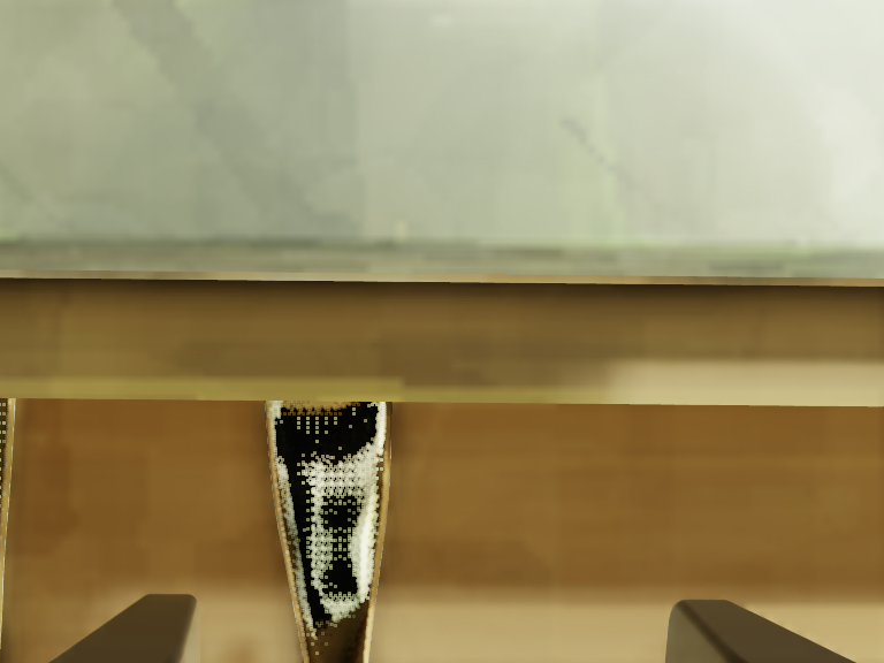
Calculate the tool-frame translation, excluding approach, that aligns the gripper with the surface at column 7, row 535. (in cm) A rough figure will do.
6 cm left / 5 cm down.
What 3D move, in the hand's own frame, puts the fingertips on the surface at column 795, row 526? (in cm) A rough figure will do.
8 cm right / 5 cm down / 14 cm forward.
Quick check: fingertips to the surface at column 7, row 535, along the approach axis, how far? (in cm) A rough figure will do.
14 cm.
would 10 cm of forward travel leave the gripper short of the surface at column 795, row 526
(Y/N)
Y.
